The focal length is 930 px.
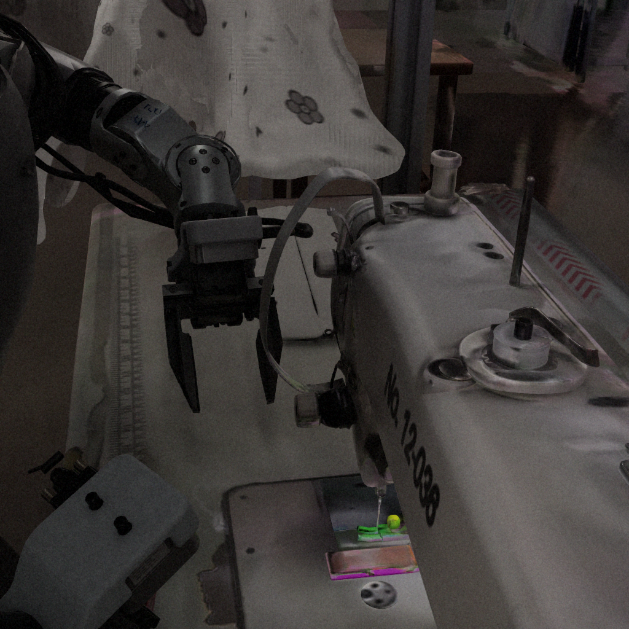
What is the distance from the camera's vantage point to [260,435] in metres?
0.683

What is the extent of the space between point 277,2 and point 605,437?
926 millimetres

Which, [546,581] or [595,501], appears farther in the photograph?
[595,501]

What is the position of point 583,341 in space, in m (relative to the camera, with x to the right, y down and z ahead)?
(0.107, 0.011, 0.370)

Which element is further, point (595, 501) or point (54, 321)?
point (54, 321)

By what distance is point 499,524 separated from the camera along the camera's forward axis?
0.276m

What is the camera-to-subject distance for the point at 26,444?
1.988 metres

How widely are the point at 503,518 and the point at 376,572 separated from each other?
297 mm

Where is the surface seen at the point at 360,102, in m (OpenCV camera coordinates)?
(0.056, -0.257, 1.132)

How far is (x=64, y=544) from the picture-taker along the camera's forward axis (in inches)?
14.02

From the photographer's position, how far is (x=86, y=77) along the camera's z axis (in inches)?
28.86

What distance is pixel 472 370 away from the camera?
0.341m

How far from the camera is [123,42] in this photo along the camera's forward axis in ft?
3.935

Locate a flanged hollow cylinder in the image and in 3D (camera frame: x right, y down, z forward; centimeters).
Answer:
(449, 163), at (6.8, -7.6, 46.8)

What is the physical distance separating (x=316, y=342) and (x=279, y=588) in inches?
11.65

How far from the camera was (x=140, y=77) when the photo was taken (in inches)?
48.31

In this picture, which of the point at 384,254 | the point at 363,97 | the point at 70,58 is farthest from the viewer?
the point at 363,97

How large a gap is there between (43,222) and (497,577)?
1.122m
